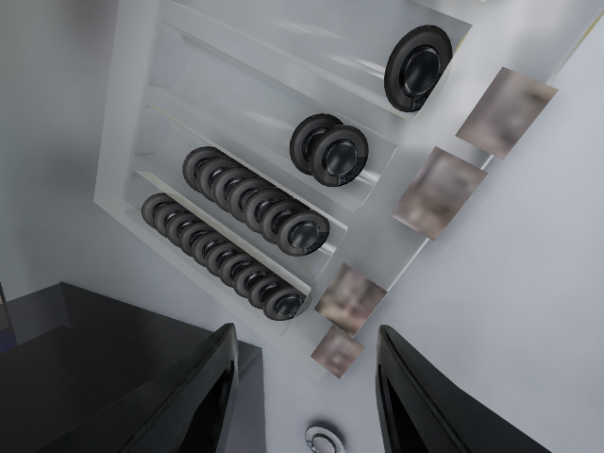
In camera coordinates, the spot at pixel column 403, row 66 has a depth of 111 mm.
Comparing how far the spot at pixel column 280, row 449 and the spot at pixel column 525, row 374 are from the camera, the nearer is the spot at pixel column 525, row 374.
The distance from the camera to the spot at pixel column 98, row 209 is 260 mm.
When the spot at pixel column 487, row 434 and the spot at pixel column 323, row 175 are compared by camera distance, the farther is the spot at pixel column 323, row 175.
The spot at pixel column 555, row 173 is at a depth of 120 mm.
